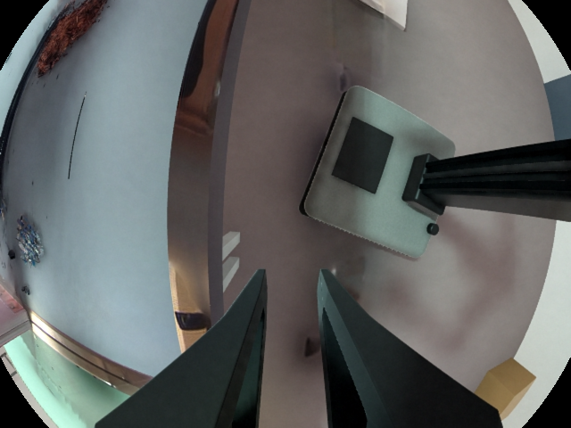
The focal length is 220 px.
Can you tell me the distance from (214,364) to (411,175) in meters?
0.71

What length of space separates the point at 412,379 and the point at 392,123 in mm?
737

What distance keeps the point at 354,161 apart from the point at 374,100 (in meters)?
0.23

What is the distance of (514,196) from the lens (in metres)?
0.23

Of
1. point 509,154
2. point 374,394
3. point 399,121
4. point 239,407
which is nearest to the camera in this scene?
point 374,394

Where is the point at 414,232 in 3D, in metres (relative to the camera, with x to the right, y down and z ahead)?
(0.427, 0.061, 0.642)

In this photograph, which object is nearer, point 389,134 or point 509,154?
point 509,154

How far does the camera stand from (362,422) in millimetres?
47

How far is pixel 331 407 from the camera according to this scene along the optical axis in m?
0.05

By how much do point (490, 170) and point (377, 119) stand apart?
39.9 cm

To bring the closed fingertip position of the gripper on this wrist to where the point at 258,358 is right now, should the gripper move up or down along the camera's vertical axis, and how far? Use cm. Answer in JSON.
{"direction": "down", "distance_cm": 2.3}

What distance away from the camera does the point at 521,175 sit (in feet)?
0.71

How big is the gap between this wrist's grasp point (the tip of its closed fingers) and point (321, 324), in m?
0.02

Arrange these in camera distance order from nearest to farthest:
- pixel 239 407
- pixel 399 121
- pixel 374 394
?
pixel 374 394, pixel 239 407, pixel 399 121

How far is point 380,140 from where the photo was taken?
0.61 meters

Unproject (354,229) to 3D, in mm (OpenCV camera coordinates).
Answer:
(211, 48, 649)

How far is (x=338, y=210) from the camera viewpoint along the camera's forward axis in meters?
0.63

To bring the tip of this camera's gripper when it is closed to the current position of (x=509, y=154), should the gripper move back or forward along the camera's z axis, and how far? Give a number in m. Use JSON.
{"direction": "forward", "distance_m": 0.151}

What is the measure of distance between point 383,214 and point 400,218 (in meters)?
0.06

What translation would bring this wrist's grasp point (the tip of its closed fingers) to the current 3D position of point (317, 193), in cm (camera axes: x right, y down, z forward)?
(8.9, -8.7, 54.8)

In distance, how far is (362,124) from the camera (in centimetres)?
60.3

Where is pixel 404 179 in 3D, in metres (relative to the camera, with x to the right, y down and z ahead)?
(0.380, -0.110, 0.626)

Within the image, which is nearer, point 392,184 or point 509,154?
point 509,154

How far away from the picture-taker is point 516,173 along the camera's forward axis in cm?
22.9

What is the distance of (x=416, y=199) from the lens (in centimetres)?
54.9

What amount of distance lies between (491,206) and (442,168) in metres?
0.18
